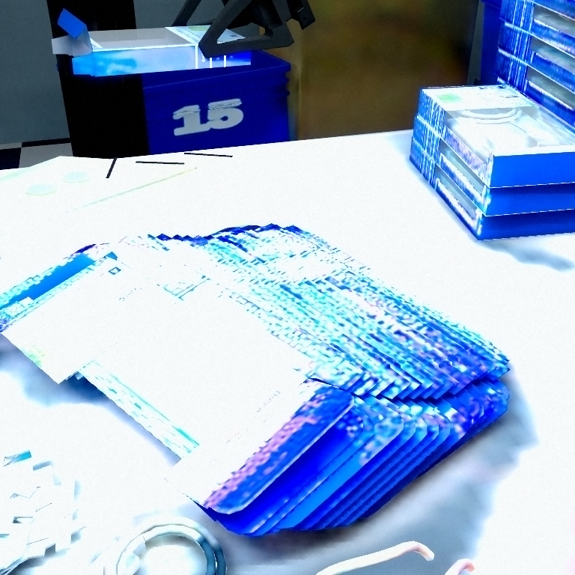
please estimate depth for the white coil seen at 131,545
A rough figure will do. 25 cm.
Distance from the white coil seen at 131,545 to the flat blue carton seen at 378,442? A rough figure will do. It's about 10 cm.
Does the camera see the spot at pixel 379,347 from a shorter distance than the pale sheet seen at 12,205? yes
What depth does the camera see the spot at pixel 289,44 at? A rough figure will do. It's roughly 61 cm from the lens.
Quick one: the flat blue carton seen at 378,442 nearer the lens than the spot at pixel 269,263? yes
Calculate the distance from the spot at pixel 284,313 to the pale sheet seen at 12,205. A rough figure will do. Approximately 27 cm.
